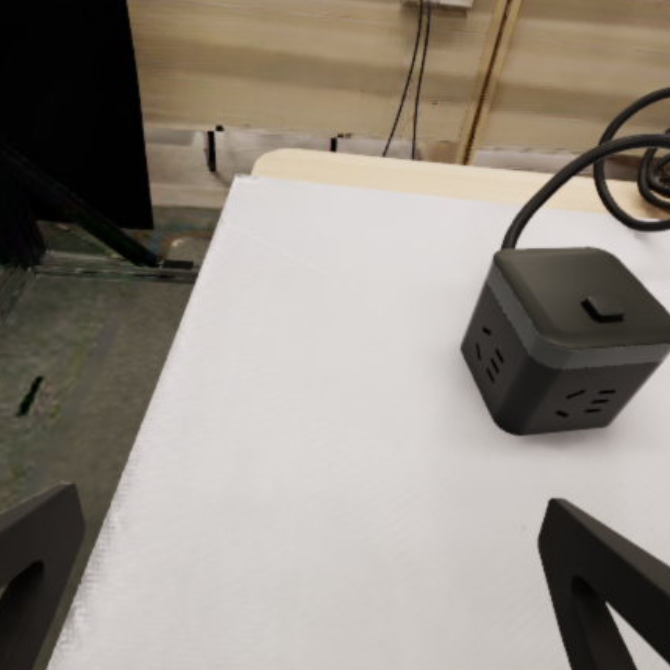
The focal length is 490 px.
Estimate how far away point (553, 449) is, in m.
0.208
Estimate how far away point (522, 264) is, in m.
0.205
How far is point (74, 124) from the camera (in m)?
1.144
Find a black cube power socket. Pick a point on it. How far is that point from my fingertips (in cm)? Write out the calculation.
Where the fingertips would meet: at (314, 512), depth ≈ 10.6 cm
Black cube power socket: at (530, 352), depth ≈ 18.4 cm
Ahead = object depth − fingertip depth = 18.4 − 10.6 = 7.8 cm
Right of the fingertips ≈ 7.7 cm
Down from the fingertips ≈ -3.1 cm
Straight-line distance = √(ahead² + right² + down²) = √(7.8² + 7.7² + (-3.1)²) = 11.4 cm
